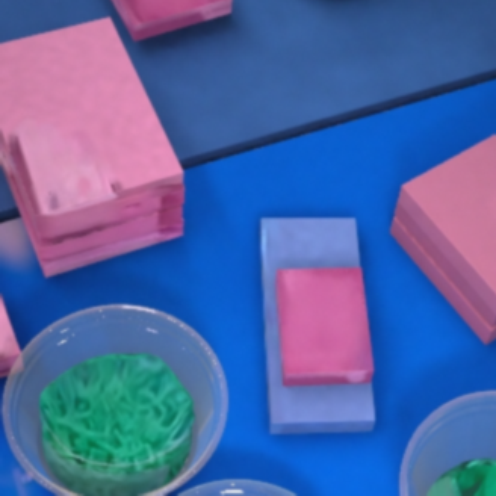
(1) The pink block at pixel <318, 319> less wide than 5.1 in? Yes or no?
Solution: Yes
